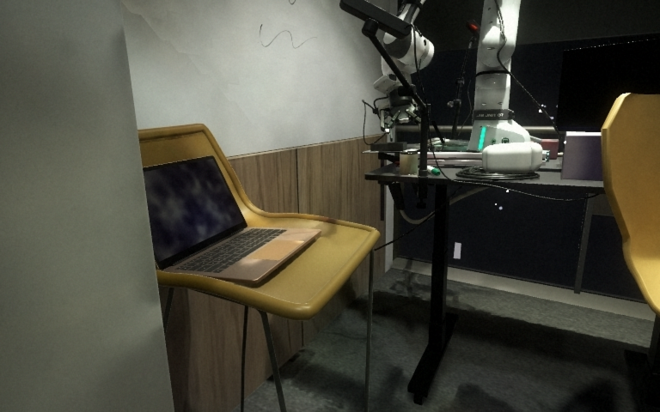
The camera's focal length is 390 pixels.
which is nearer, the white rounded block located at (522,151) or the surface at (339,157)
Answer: white rounded block located at (522,151)
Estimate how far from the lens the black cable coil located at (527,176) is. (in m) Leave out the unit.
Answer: 1.106
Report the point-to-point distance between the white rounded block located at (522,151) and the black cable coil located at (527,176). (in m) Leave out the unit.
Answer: 0.076
